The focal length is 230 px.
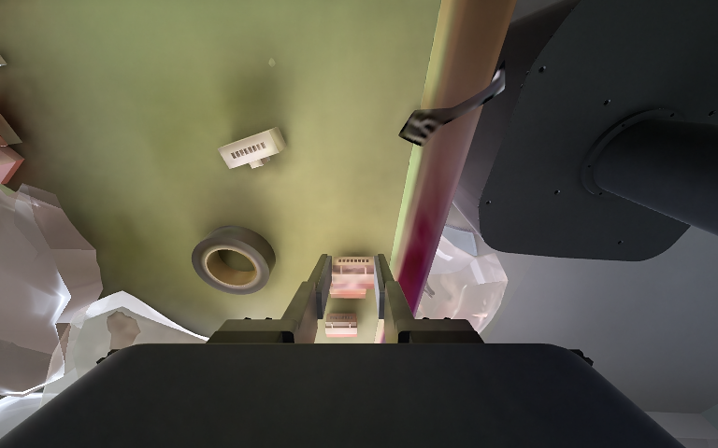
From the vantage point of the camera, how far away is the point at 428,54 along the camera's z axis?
127 millimetres

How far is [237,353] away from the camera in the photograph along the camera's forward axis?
0.218 ft

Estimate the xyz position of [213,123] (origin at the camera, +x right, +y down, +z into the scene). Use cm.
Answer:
(-9.0, -6.3, 14.5)

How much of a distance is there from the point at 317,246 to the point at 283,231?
0.03m

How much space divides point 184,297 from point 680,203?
72.6 cm

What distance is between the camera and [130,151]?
0.503ft

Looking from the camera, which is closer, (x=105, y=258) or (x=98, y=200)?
(x=98, y=200)

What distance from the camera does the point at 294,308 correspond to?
98 mm

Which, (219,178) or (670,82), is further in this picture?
(670,82)

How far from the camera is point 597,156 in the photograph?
1.677 ft

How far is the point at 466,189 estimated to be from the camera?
2.144ft

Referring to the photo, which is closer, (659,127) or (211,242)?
(211,242)

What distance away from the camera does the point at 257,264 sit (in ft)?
0.59

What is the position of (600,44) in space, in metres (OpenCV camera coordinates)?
(0.438, -0.327, 0.422)

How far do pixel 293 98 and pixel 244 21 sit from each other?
41mm

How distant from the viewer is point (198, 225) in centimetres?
18.2

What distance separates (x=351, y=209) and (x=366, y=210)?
1.2 centimetres
